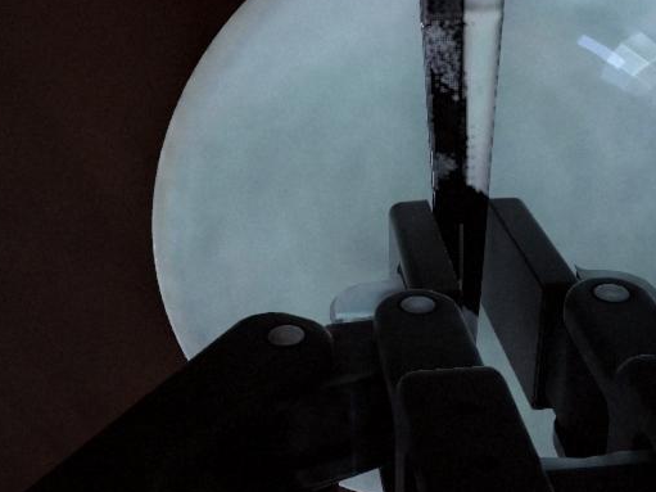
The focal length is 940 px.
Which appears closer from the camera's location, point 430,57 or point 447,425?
point 447,425

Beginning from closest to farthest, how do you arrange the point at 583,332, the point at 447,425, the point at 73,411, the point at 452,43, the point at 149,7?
1. the point at 447,425
2. the point at 583,332
3. the point at 452,43
4. the point at 149,7
5. the point at 73,411

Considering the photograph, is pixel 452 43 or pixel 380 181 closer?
pixel 452 43

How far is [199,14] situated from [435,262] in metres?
0.091

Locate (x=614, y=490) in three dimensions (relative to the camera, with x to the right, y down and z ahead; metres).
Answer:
(0.029, 0.025, 0.095)

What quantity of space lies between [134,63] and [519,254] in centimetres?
10.3

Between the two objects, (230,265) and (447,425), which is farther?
(230,265)

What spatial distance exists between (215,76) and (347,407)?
0.077 meters

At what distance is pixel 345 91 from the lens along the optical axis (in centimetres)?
20.4

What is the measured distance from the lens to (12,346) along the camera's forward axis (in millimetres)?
236

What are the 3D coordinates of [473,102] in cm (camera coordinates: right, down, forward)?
(2.4, -2.4, 15.4)

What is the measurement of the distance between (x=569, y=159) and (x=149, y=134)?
9.6 centimetres

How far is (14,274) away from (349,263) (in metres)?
0.081

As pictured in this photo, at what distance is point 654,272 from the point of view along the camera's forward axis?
219 millimetres

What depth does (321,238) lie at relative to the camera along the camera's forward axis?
0.219m

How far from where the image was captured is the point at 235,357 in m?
0.115

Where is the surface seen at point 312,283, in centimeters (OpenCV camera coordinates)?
(-0.4, 0.9, 22.0)

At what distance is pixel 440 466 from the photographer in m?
0.088

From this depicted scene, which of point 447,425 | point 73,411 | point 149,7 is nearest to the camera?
point 447,425

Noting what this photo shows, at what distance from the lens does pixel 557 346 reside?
0.135 m

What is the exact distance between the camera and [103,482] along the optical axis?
9.5 centimetres

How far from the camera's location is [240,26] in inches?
6.66

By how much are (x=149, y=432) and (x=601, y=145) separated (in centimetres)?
14.5
